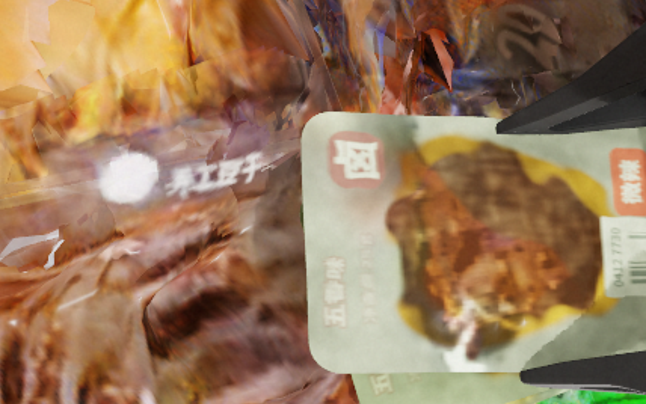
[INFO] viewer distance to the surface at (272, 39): 0.621 meters
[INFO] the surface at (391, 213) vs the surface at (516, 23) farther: the surface at (516, 23)
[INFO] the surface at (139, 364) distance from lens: 0.568 meters
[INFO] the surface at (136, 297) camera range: 0.583 meters
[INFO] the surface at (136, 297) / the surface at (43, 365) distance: 0.034 meters
